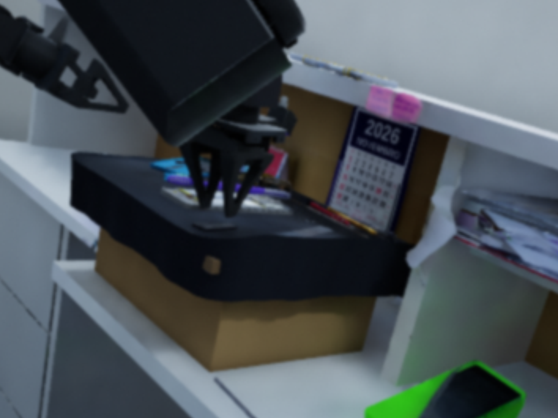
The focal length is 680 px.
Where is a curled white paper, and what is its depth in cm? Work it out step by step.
Location: (437, 229)
Opposite edges: (423, 261), (460, 179)
Size in pixels = √((460 − 423)² + (261 − 179)²) = 90 px
Physical size ≈ 10.1 cm
Depth = focal length × physical size ÷ size in pixels = 680 × 10.1 ÷ 90 = 76.3 cm
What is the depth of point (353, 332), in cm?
90.2
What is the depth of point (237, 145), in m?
0.67
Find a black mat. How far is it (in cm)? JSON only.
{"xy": [155, 221], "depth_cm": 74.8}
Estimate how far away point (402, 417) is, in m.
0.70
